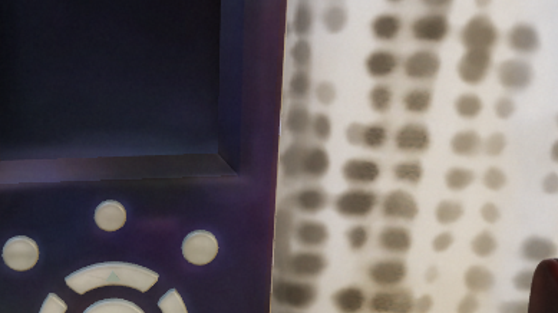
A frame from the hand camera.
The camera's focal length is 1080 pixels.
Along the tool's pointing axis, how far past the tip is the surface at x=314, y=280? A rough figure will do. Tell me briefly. Something like 3 inches.
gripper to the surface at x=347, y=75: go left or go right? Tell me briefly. That's right.
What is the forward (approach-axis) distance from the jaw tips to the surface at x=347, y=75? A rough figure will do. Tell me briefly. 3 inches in the pointing direction.
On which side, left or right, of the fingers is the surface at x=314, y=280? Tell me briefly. I'd say right.
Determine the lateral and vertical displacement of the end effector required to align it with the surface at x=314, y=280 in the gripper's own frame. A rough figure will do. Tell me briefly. Shift 1 inch to the right and 2 inches down.
